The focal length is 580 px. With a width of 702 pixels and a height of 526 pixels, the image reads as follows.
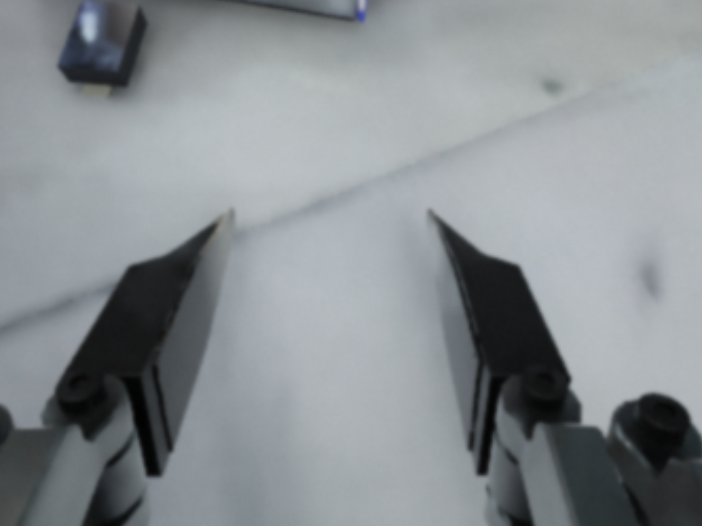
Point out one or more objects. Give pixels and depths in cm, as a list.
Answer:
- small electronic component (108, 49): 17.2 cm

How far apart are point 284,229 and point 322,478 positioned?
6.6 centimetres

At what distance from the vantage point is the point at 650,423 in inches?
2.75

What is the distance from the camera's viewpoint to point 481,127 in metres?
0.18

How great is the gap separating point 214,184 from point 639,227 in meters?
0.13

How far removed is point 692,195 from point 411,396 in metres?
0.10

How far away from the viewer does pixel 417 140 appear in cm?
17.7

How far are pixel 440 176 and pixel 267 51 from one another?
0.07 m

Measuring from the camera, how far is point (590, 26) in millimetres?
190

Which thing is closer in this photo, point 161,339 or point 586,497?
point 586,497

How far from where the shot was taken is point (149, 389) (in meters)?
0.09

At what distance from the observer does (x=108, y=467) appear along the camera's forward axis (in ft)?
0.25

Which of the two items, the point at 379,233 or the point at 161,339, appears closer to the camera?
the point at 161,339

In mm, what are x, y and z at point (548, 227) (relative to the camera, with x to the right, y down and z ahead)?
(59, -12, 172)

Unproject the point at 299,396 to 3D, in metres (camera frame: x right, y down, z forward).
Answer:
(-0.013, 0.033, 0.159)

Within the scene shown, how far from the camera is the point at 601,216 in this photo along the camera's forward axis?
17.3 cm

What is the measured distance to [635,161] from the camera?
17.7 cm
